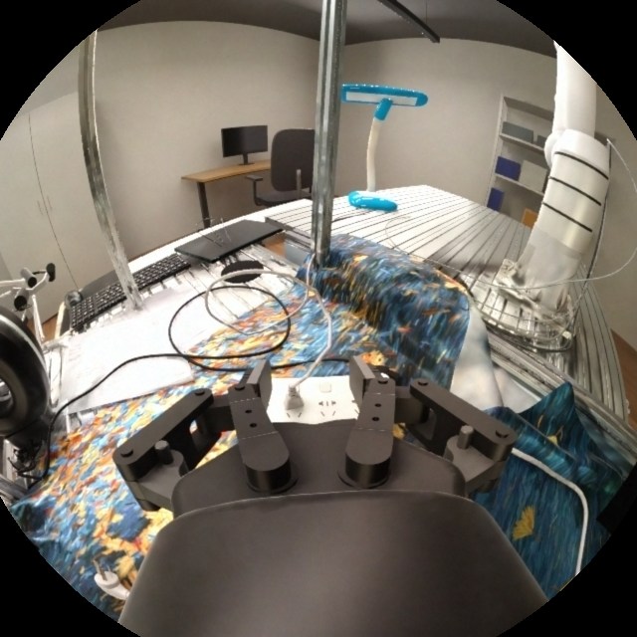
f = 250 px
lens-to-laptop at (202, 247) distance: 26in.
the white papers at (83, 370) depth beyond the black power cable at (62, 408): 3in.
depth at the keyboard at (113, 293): 20in.
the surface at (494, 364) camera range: 13in.
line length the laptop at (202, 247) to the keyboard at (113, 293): 11in.
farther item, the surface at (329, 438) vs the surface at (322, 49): The surface at (322, 49).
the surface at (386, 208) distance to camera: 30in.
